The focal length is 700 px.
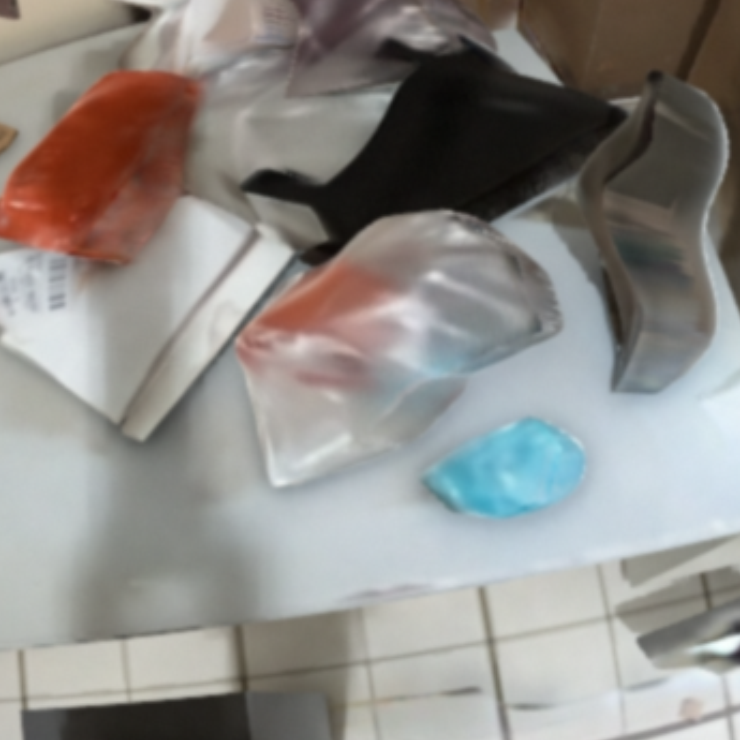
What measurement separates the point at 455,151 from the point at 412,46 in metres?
0.09

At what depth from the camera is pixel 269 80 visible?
1.581ft

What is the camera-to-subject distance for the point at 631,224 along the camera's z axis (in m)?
0.36

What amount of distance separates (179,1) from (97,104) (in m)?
0.21

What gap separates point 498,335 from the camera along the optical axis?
378 millimetres

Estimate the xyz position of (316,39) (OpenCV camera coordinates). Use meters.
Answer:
(-0.034, -0.252, 0.489)

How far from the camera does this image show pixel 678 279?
387mm

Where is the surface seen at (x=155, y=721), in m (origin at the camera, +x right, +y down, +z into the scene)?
(-0.117, 0.193, 0.335)

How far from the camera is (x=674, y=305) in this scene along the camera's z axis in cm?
39.1

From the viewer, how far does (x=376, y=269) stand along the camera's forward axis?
0.38 m

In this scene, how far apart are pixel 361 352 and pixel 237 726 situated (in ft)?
0.70

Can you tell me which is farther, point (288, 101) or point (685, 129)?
point (288, 101)

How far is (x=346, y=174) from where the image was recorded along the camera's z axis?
17.93 inches

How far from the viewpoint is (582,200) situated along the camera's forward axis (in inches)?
14.90

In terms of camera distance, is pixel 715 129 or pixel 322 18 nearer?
pixel 715 129

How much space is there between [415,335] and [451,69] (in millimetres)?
241
